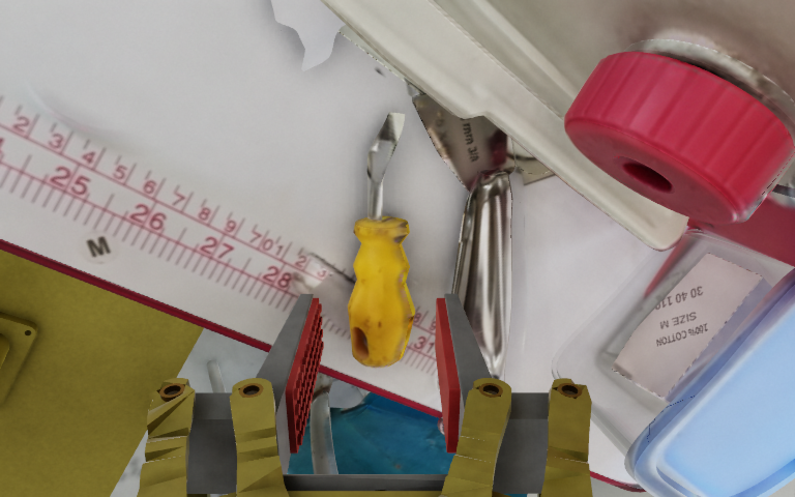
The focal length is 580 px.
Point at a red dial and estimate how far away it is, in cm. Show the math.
Position in the image: (685, 168)
Endpoints: (586, 79), (772, 190)
Span in pixels = sqrt((772 - 586)^2 + (190 - 79)^2) = 217 px
Real span ≈ 4.2 cm
Depth = focal length * real span / span in pixels = 580 * 4.2 / 217 = 11.2 cm
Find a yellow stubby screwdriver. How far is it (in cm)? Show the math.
Position in the image: (374, 308)
Endpoints: (381, 128), (381, 368)
Span in pixels = 368 - 128 = 240 px
Real span ≈ 9.1 cm
Depth = focal length * real span / span in pixels = 580 * 9.1 / 240 = 22.0 cm
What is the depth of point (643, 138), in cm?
10.9
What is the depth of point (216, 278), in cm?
21.4
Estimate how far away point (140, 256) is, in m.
0.201
